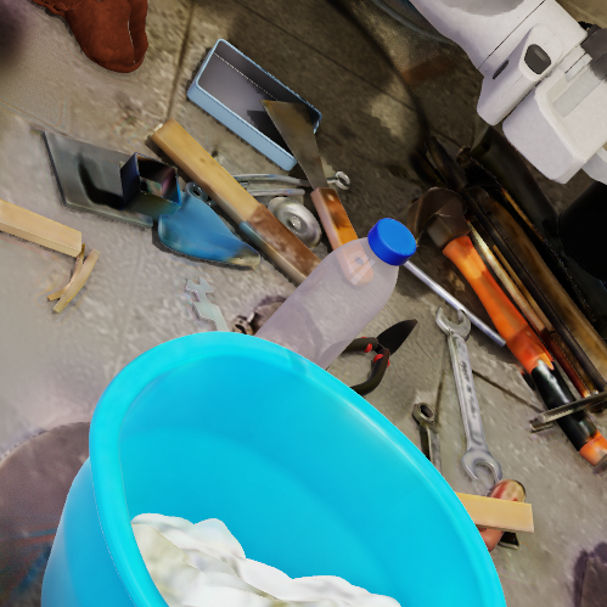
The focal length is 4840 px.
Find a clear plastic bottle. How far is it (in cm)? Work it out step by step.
Pixel: (349, 290)
Endpoints: (304, 280), (359, 332)
Size in pixels = √((359 - 304)² + (332 - 280)²) = 76 px
Physical size ≈ 6.3 cm
Distance = focal length × physical size / size in pixels = 4840 × 6.3 / 76 = 401.2 cm
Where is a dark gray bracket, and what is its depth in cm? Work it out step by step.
Pixel: (85, 184)
Endpoints: (52, 166), (181, 201)
Size in pixels = √((181 - 52)² + (201 - 166)²) = 134 px
Physical size ≈ 11.5 cm
Distance = focal length × physical size / size in pixels = 4840 × 11.5 / 134 = 415.4 cm
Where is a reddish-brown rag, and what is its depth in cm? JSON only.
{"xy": [111, 32], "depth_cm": 419.7}
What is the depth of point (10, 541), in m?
3.74
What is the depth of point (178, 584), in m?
3.70
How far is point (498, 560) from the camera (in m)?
4.10
